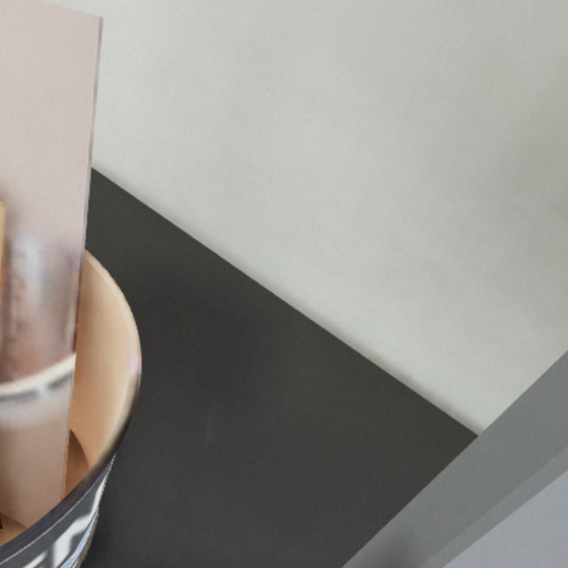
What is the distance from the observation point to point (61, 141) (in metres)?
0.11

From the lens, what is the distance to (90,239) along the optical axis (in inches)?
10.12

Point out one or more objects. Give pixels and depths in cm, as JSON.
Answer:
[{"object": "pale ruler", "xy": [36, 53], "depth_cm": 10.8}]

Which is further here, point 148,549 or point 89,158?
point 148,549

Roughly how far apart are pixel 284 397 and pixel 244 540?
0.07 m

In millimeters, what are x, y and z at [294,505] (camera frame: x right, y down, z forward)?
(4, 94, 207)

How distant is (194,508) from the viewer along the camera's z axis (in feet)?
0.62

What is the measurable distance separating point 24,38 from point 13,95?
0.01 metres

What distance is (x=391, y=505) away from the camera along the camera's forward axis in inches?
8.82

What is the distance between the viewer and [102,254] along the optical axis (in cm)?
25.3

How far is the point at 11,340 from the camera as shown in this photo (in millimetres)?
136

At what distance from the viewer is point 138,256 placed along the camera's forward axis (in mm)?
262

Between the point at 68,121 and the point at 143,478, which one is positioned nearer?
the point at 68,121

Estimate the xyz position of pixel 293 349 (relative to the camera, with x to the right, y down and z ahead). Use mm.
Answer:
(4, 35, 261)

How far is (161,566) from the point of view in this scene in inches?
6.78

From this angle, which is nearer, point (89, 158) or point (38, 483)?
point (89, 158)

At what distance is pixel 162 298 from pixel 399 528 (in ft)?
0.65
